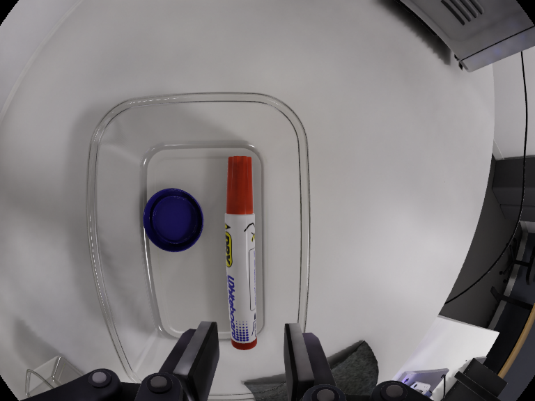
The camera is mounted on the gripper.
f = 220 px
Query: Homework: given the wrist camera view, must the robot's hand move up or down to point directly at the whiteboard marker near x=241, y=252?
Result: Up
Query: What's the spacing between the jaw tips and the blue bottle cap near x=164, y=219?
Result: About 9.6 cm
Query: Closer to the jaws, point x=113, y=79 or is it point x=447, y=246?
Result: Point x=113, y=79
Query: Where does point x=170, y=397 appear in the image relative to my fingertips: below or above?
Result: Below
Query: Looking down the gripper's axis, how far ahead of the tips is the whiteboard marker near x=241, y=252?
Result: About 4.5 cm
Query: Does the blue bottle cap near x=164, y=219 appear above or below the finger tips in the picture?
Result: Above
